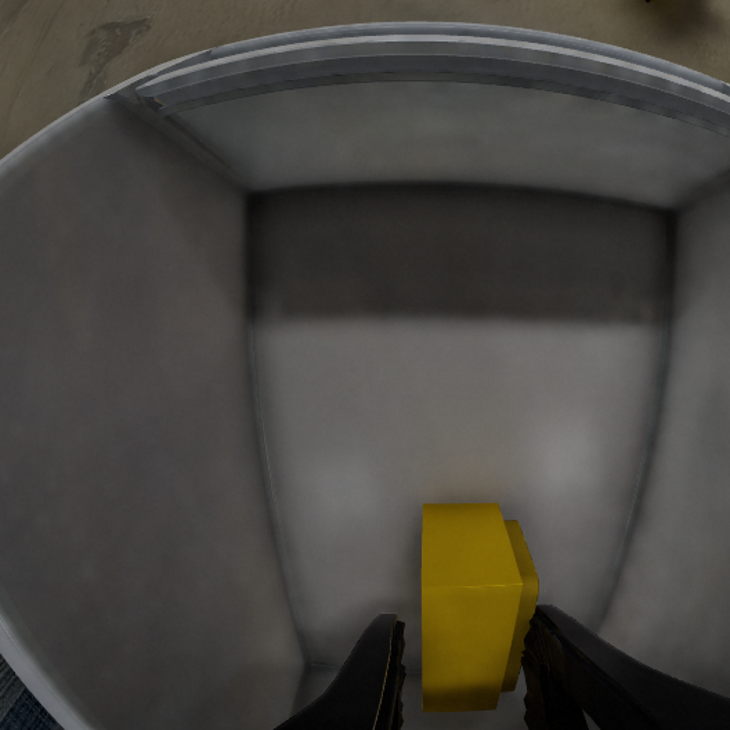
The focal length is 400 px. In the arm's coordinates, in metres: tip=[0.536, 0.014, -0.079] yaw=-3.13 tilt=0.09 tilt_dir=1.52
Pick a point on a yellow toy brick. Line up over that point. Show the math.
Yellow toy brick: at (469, 538)
Spot straight below the gripper: (465, 621)
Error right in the image ≈ 0.000 m
Error up in the image ≈ 0.019 m
Image right, in the arm's axes = (cos(yaw), sin(yaw)) = (cos(-3.13), sin(-3.13)) = (-1.000, -0.012)
Image up, in the arm's axes = (-sin(yaw), cos(yaw)) = (0.012, -1.000)
Move = error right * image right + error up * image up = 0.000 * (-1.000, -0.012) + 0.019 * (0.012, -1.000) = (0.000, -0.019) m
Goal = tip + move = (0.536, 0.014) + (0.000, -0.019) = (0.536, -0.005) m
Length of the move = sqrt(0.000^2 + (-0.019)^2) = 0.019 m
Already lined up (within 0.02 m)? 0.019 < 0.02, so yes
